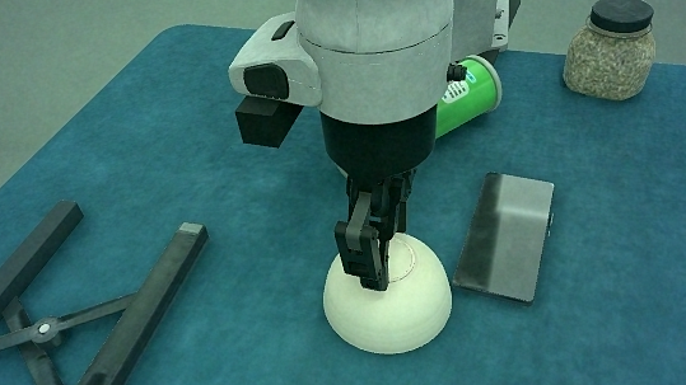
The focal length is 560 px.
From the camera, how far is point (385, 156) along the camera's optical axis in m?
0.34

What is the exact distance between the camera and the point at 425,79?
0.30 metres

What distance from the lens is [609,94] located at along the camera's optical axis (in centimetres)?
68.0

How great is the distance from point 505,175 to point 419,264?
18.8 cm

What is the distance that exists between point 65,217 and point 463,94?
454mm

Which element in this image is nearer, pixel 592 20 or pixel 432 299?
pixel 432 299

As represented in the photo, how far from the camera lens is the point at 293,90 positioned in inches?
12.91

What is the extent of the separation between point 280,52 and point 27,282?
1.306ft

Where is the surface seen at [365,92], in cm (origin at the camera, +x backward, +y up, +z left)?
(-30.1, 5.4, -1.2)

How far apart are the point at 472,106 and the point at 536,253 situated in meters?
0.20

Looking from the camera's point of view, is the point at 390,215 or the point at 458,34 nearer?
the point at 390,215

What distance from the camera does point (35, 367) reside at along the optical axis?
1.555 ft

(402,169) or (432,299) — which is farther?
(432,299)

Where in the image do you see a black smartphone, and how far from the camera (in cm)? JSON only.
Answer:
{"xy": [517, 239], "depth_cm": 53.3}

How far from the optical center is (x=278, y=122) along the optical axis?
13.52 inches

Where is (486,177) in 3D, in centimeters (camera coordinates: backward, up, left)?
(-59.7, 1.6, -15.3)

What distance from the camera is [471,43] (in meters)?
0.76

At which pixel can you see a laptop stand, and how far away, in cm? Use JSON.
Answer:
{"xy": [161, 291], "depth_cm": 50.3}

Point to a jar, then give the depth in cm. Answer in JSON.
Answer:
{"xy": [606, 66], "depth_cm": 65.9}

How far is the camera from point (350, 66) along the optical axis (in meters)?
0.29
